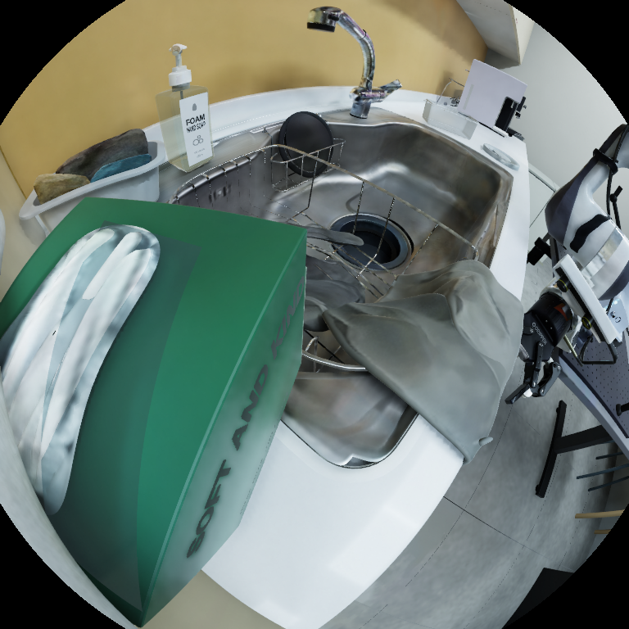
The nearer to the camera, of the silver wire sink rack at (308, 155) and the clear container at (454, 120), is the silver wire sink rack.
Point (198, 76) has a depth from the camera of 28.6 cm.
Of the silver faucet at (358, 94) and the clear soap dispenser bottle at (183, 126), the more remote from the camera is the silver faucet.
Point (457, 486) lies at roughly 80.7 cm from the camera.
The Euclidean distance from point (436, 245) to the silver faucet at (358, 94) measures 43.4 cm.
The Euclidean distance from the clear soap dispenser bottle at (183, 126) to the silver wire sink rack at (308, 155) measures 20.8 cm.
